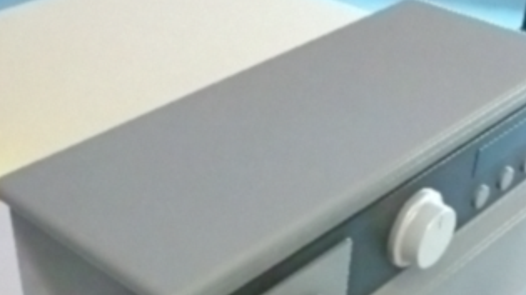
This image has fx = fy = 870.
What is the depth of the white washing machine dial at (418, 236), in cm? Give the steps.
Actual span ≈ 4.8 cm
Edges: (404, 266), (439, 195)
Span in the image = √((439 − 404)² + (266 − 195)²) = 79 px
Depth = focal length × actual span / span in the image = 870 × 4.8 / 79 = 52.9 cm
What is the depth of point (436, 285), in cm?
55.9
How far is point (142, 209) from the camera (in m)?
0.44
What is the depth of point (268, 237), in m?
0.42
